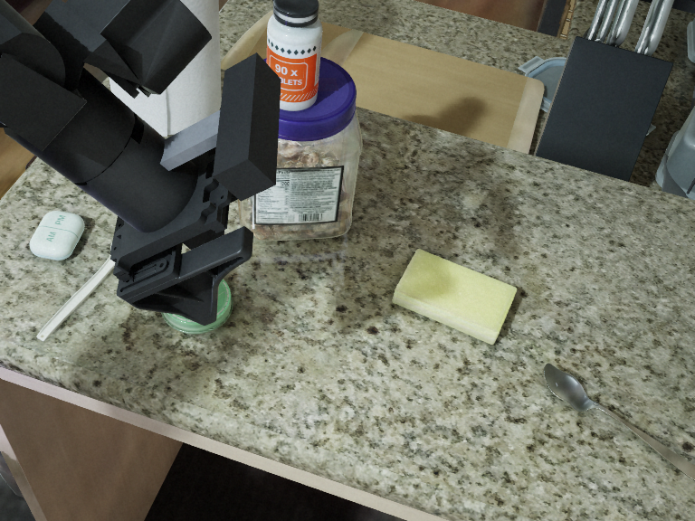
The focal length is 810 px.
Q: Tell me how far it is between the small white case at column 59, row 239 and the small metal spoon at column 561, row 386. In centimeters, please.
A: 53.7 centimetres
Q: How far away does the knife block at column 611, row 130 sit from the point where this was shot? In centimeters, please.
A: 105.2 centimetres
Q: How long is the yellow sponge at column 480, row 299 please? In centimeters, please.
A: 11.5 centimetres
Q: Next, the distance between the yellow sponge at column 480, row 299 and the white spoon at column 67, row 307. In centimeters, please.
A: 42.2 centimetres
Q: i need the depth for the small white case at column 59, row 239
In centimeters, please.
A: 84.3 centimetres
